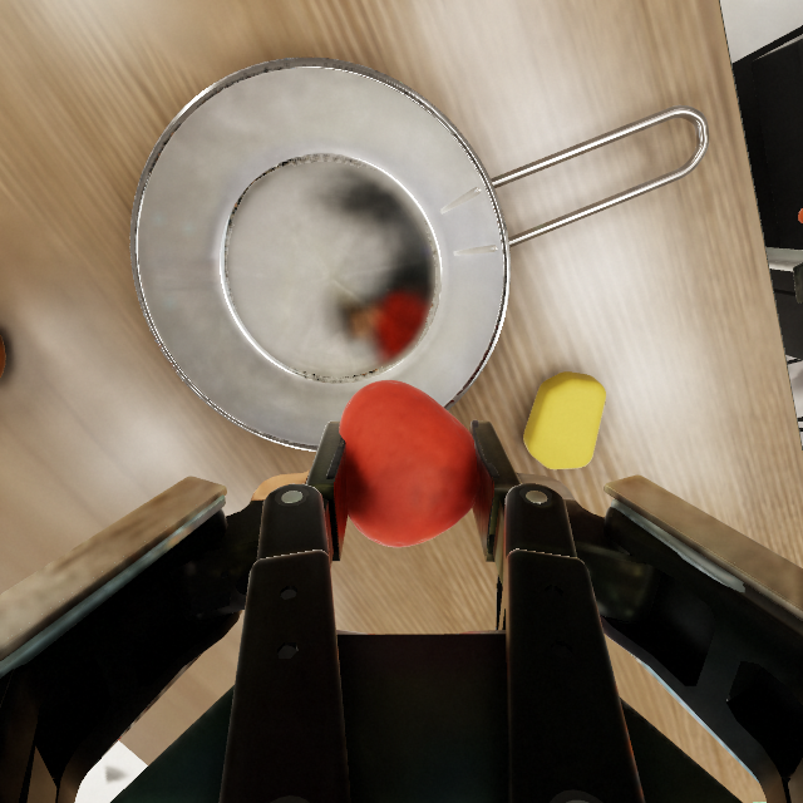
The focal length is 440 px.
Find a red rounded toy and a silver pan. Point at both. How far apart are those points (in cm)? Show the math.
Red rounded toy: pixel (387, 442), depth ≈ 10.9 cm
Silver pan: pixel (271, 276), depth ≈ 18.2 cm
Difference across the image ≈ 8.0 cm
Depth difference = 18.2 - 10.9 = 7.3 cm
Straight-line distance = √(difference across the image² + depth difference²) = √(8.0² + 7.3²) = 10.8 cm
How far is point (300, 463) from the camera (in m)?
0.218
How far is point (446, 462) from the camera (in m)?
0.108
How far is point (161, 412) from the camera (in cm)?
20.8
